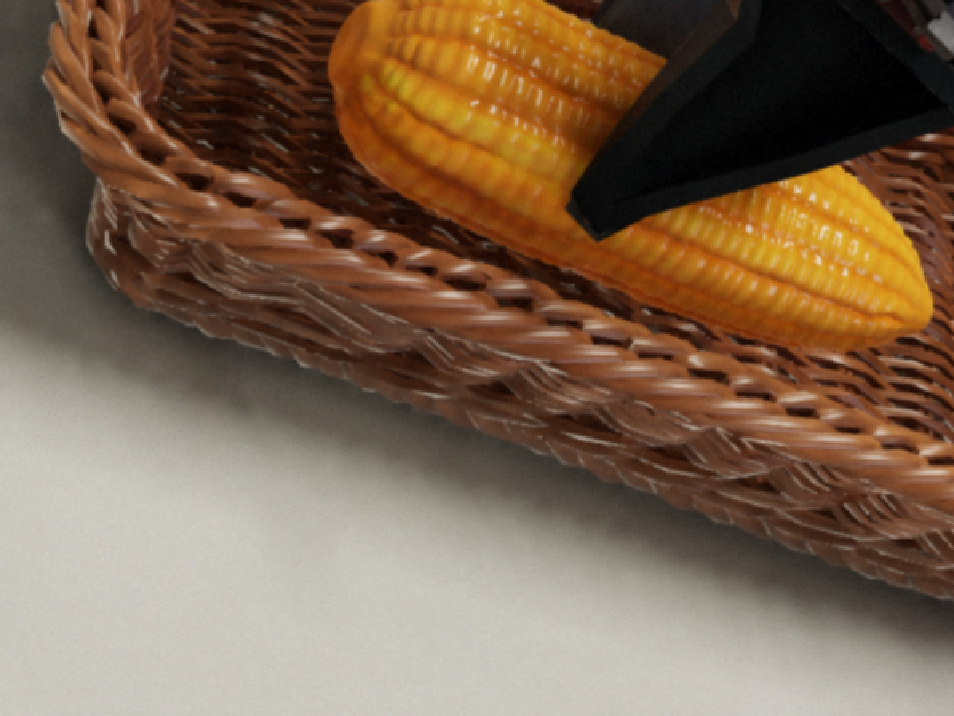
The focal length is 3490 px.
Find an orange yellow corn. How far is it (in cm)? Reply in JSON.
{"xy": [461, 101], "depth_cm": 67.2}
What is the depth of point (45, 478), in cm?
67.1
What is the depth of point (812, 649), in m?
0.744
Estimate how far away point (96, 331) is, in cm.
70.2
